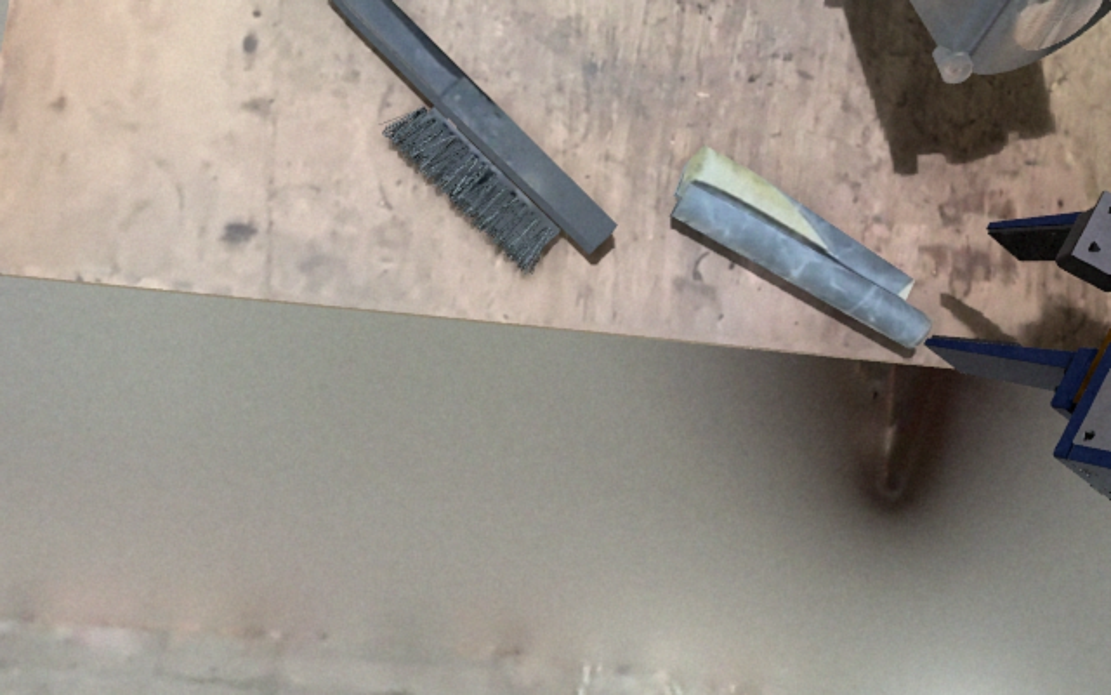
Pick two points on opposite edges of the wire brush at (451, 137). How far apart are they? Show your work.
Actual size ≈ 5.5 cm
Edge pixels: (418, 171), (491, 98)
Size in pixels = √((491 - 418)² + (171 - 98)²) = 103 px
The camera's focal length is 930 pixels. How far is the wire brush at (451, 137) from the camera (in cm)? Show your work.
Depth = focal length · actual size / size in pixels = 930 · 5.5 / 103 = 49.7 cm
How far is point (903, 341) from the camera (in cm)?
49.7
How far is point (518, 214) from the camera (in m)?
0.49
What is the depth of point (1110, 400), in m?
0.32
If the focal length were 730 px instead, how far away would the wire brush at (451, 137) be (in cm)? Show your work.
Depth = focal length · actual size / size in pixels = 730 · 5.5 / 103 = 39.0 cm
